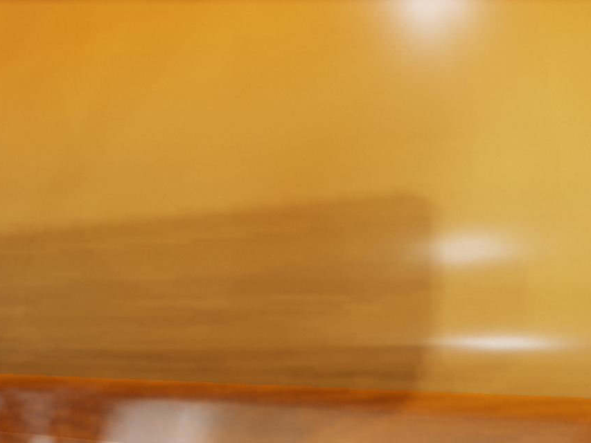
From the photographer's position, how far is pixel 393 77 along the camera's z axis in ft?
0.073

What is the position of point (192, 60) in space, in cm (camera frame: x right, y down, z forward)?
(-0.6, -0.9, 2.8)

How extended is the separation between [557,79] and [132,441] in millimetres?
37

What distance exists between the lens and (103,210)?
0.027 metres

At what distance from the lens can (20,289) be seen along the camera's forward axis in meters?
0.027

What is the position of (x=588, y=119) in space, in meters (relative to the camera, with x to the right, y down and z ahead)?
(0.011, -0.004, 0.018)

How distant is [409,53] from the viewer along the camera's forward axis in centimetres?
2.2

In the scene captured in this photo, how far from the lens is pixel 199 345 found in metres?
0.023

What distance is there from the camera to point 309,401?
0.022 meters

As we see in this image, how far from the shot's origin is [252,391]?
0.022 m

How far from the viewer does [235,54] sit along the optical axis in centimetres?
2.7

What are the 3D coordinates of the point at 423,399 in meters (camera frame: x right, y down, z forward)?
(0.005, 0.007, 0.019)

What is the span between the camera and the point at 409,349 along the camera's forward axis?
0.062ft

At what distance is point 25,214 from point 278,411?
0.019 meters

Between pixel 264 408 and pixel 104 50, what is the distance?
2.4 centimetres
